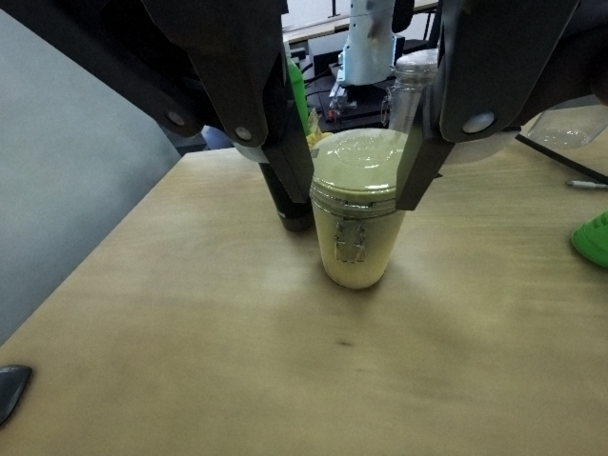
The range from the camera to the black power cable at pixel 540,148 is 32.5 cm.
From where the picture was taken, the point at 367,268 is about 19.8 cm away.
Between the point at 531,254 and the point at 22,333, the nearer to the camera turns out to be the point at 531,254.
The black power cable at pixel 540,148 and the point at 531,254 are 23.5 cm apart.
